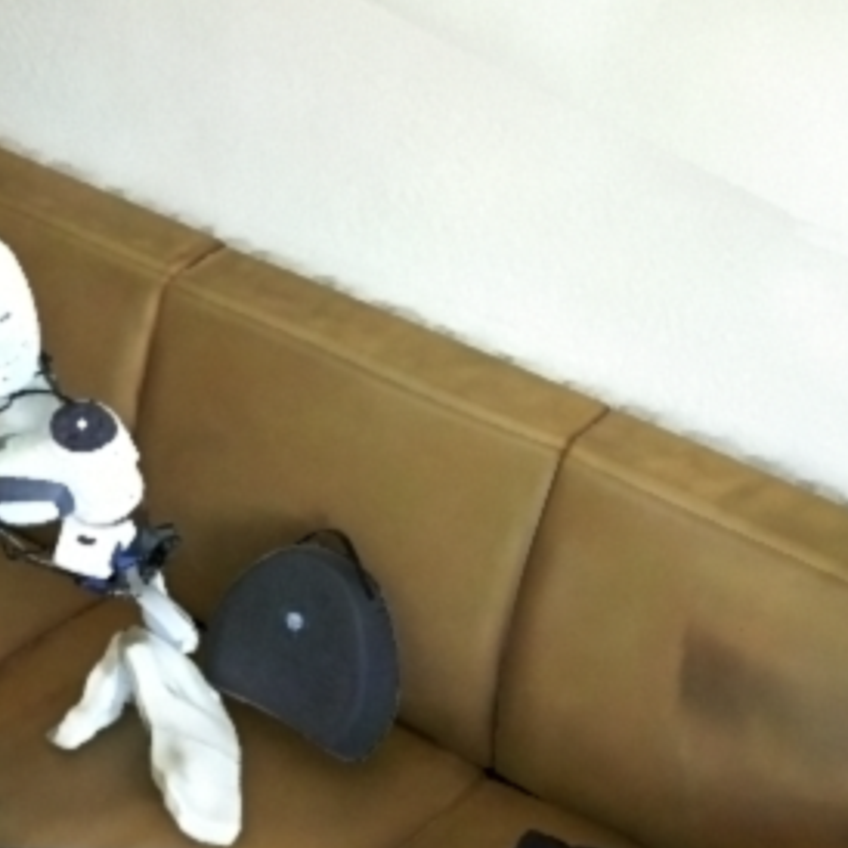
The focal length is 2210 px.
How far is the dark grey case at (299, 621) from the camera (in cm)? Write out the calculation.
Actual size ≈ 23.7 cm
Opposite edges: (232, 582), (398, 678)
Size in pixels = sqrt((398 - 232)^2 + (678 - 582)^2) = 192 px
Distance from the camera = focal length * actual size / size in pixels = 2210 * 23.7 / 192 = 272.8 cm
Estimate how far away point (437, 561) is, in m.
2.66
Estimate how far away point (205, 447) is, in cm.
281.6
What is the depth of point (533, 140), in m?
2.51
